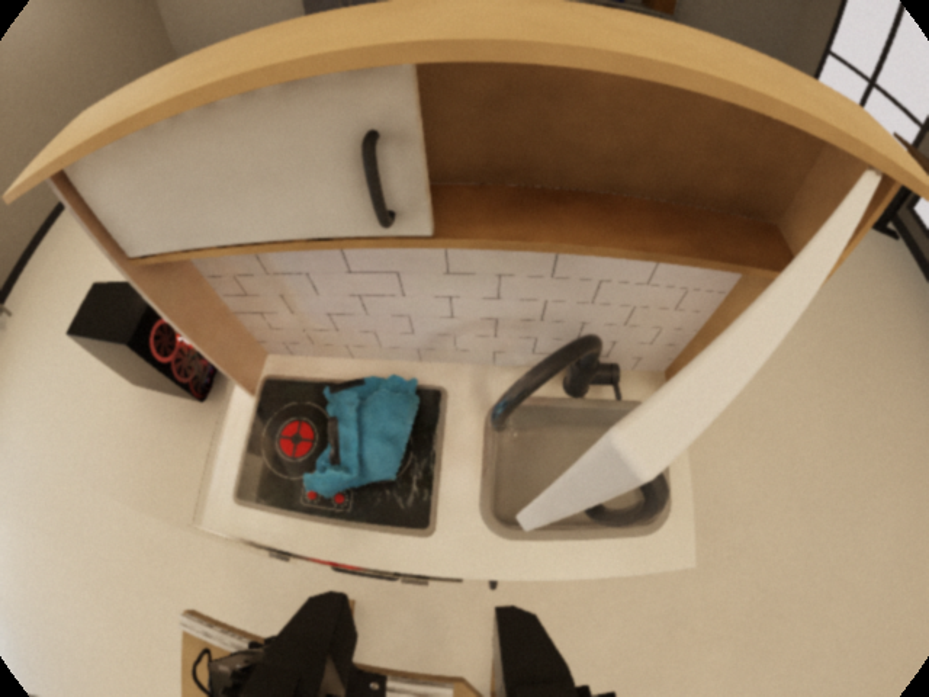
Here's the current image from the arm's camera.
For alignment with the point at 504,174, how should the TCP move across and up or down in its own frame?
Right by 4.2 centimeters; up by 18.5 centimeters.

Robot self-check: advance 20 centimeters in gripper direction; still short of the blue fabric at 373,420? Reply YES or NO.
YES.

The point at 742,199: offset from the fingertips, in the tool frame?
Right by 24.1 centimeters; up by 18.3 centimeters; forward by 17.1 centimeters.

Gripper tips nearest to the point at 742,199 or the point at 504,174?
The point at 504,174.

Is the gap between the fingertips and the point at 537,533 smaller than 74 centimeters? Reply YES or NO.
YES.

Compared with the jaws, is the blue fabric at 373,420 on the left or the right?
Left.

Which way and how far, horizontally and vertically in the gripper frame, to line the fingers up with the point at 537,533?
Right by 9.7 centimeters; down by 17.4 centimeters.

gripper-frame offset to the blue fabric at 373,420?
Left by 9.6 centimeters; down by 5.4 centimeters; forward by 33.8 centimeters.

